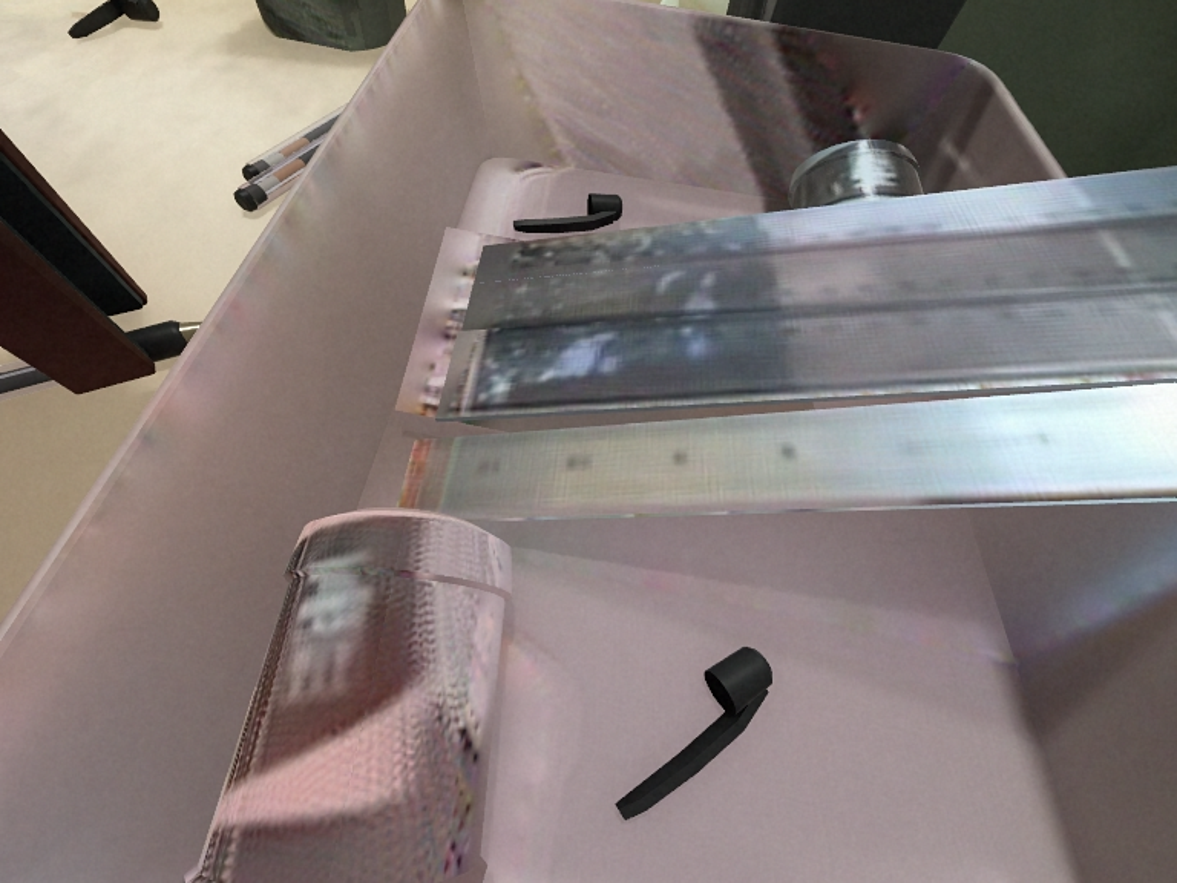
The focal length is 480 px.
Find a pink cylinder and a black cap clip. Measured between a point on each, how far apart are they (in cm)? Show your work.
Pink cylinder: at (417, 604), depth ≈ 9.4 cm
Black cap clip: at (108, 8), depth ≈ 26.2 cm
Difference in the image plane ≈ 35.1 cm
Depth difference = 26.2 - 9.4 = 16.8 cm
Straight-line distance = sqrt(difference in the image plane^2 + depth difference^2) = sqrt(35.1^2 + 16.8^2) = 38.9 cm
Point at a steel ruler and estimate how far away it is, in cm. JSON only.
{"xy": [906, 445], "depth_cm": 11.8}
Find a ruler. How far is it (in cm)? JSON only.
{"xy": [1073, 201], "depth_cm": 14.5}
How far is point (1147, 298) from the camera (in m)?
0.124
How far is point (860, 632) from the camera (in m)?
0.138
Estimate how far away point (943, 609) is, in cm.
14.4
